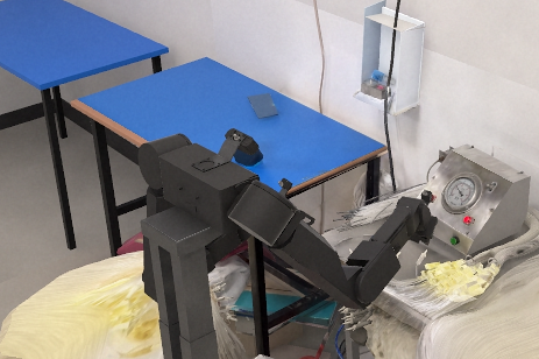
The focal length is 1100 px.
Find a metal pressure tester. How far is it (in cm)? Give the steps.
Location: (474, 182)
Endpoints: (450, 245), (495, 157)
Size in the image = sqrt((495 - 450)**2 + (245 - 157)**2) = 99 px
True size ~ 29.8 cm
Depth = focal length * true size / size in the image = 1100 * 29.8 / 99 = 331.1 cm
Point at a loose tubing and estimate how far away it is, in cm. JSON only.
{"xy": [373, 216], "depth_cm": 331.3}
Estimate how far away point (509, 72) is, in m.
3.238
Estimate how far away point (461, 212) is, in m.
3.126
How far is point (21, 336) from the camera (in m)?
3.594
